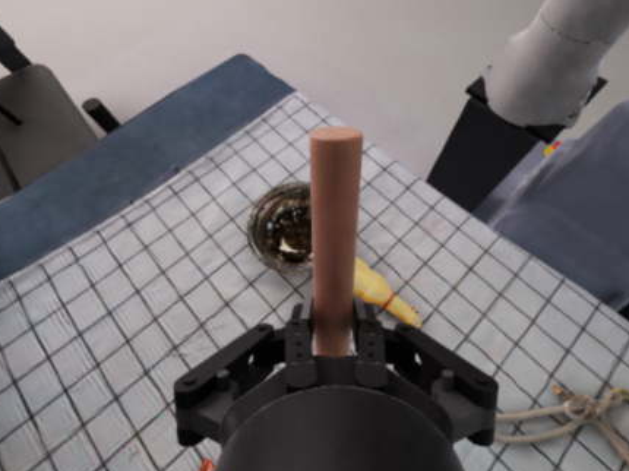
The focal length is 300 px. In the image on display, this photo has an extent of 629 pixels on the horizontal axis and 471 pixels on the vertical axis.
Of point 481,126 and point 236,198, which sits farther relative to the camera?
point 481,126

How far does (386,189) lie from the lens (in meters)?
0.46

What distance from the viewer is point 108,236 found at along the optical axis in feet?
1.48

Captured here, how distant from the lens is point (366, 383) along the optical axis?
0.370ft

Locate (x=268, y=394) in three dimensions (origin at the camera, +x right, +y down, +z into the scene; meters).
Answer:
(-0.017, 0.060, 0.122)

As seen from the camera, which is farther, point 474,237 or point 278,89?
point 278,89

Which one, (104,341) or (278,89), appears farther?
(278,89)

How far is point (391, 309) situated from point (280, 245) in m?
0.17

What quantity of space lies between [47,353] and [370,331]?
0.43m

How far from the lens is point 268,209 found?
42.5cm

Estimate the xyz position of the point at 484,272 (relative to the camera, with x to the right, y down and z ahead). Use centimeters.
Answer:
(23.3, 4.8, 40.2)

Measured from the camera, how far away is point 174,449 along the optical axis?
13.75 inches

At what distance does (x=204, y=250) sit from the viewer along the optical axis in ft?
1.43

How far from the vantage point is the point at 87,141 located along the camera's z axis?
777 millimetres

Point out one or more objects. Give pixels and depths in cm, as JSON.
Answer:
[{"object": "rope", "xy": [588, 404], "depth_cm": 32.6}, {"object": "wooden stick", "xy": [331, 214], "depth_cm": 15.3}]

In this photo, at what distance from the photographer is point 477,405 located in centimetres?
12.0

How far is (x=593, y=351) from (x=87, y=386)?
1.988 ft

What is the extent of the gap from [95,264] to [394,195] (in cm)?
43.6
